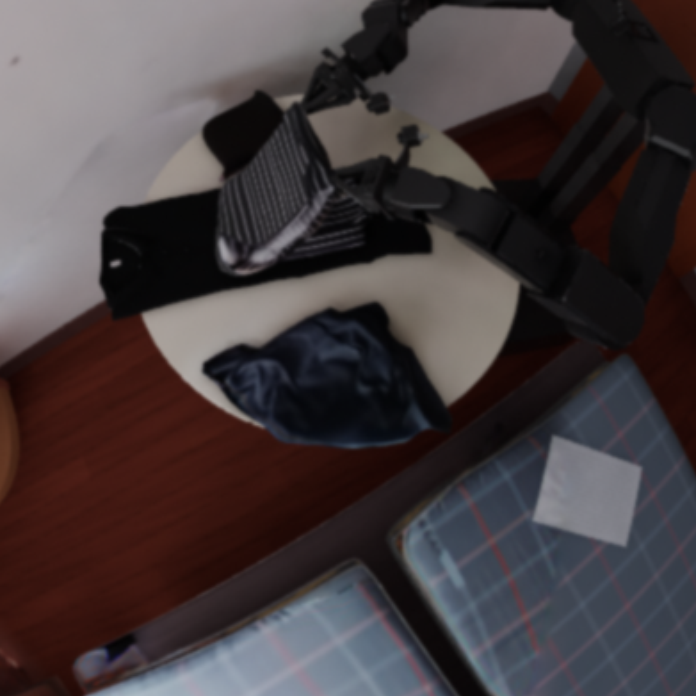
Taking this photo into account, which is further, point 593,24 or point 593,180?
point 593,180

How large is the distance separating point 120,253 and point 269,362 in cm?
38.8

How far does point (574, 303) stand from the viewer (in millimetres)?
607

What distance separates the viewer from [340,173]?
2.277 feet

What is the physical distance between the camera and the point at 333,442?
815mm

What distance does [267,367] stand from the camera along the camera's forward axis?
0.849 meters

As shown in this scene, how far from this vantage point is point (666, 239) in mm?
646

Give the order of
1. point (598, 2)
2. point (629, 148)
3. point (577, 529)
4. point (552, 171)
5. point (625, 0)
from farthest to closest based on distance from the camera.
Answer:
point (552, 171)
point (577, 529)
point (629, 148)
point (625, 0)
point (598, 2)

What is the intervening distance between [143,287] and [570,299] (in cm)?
74.4

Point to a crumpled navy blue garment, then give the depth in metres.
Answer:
(307, 383), 0.856 metres

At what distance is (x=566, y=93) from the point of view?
77.44 inches

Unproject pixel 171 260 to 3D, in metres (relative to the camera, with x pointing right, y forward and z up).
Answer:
(-0.344, 0.901, 0.172)

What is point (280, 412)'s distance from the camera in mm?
831

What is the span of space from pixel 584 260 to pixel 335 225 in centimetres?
49.4

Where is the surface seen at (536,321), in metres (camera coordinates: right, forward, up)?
(0.619, 1.518, 0.087)

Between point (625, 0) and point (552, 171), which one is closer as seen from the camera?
point (625, 0)

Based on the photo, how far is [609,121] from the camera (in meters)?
0.966

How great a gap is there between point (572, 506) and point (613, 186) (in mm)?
1687

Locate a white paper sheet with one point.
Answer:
[577,472]
